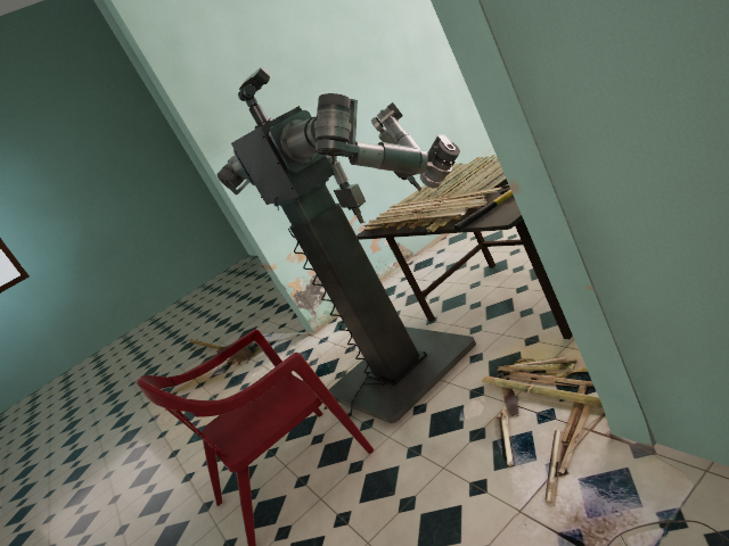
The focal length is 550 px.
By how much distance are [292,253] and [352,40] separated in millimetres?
1267

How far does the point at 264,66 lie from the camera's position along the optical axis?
9.468 ft

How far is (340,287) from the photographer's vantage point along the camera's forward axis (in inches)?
78.90

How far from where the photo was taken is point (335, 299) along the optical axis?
209.7cm

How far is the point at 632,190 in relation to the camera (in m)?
0.995

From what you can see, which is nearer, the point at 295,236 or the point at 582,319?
the point at 582,319

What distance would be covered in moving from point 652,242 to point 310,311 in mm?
2224

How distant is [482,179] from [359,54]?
1.428 m

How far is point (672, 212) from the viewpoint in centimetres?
95.8

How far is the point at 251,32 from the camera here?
284.2 centimetres

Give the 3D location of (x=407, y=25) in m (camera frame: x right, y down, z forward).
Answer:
(0.257, -1.490, 3.310)

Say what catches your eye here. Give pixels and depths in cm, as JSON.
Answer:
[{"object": "red chair", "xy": [256, 424], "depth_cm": 180.8}, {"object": "thin bamboo offcut", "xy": [549, 482], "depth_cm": 137.7}, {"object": "brown bamboo offcut", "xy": [563, 465], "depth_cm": 140.5}, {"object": "green bamboo stick", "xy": [566, 394], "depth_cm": 161.7}]

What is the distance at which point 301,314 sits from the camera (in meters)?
3.073

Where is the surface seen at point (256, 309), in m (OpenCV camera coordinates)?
(-0.790, 0.272, 4.039)

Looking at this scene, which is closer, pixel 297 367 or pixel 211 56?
pixel 297 367

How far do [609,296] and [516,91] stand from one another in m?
0.480

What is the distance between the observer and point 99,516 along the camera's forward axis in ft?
7.764

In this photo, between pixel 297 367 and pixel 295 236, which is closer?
pixel 297 367
